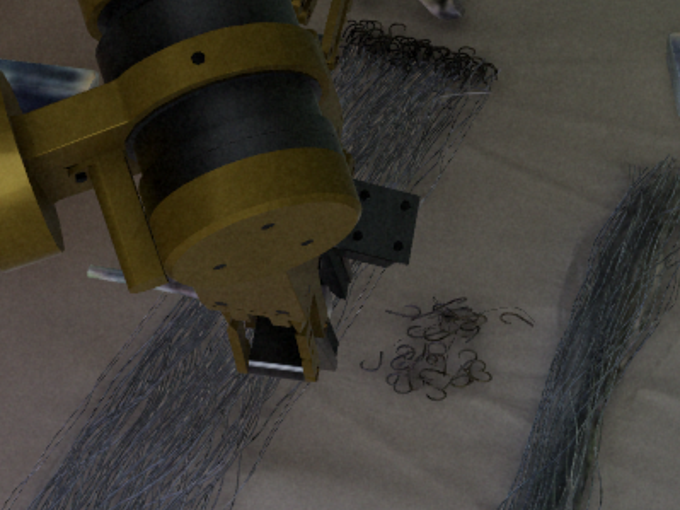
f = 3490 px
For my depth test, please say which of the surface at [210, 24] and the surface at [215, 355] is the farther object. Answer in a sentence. When the surface at [210, 24] and the surface at [215, 355] are compared by camera distance, the farther is the surface at [215, 355].
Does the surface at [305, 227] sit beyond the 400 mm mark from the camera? yep
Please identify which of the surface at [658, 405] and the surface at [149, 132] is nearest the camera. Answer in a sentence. For the surface at [658, 405] versus the surface at [149, 132], closer to the camera is the surface at [149, 132].
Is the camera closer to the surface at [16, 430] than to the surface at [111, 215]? nope
